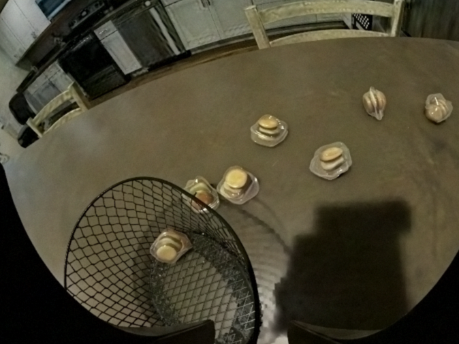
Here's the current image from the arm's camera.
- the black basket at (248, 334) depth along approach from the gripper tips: 7.1 cm
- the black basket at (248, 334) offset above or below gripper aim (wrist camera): Down by 9.5 cm
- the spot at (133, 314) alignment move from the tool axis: Left by 15.4 cm, down by 12.1 cm
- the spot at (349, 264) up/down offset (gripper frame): Down by 3.1 cm
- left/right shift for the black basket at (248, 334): Left by 0.4 cm
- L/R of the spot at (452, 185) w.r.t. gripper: Right
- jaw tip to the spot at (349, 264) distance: 14.1 cm
